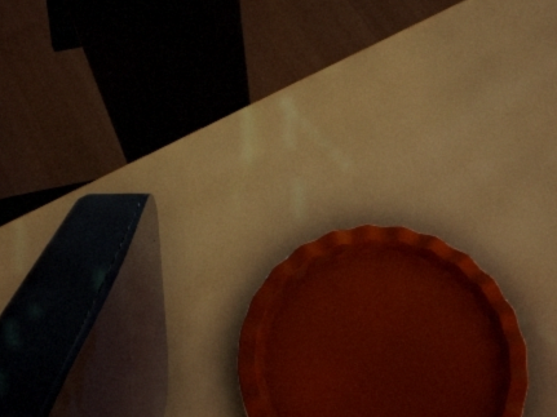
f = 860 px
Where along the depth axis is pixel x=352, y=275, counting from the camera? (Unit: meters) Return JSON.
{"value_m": 0.103}
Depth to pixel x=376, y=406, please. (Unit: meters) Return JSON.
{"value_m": 0.096}
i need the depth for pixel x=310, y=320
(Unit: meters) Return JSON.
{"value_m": 0.101}
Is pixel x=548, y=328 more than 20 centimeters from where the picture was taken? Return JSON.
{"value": false}
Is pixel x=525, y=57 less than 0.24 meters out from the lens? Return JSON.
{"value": true}
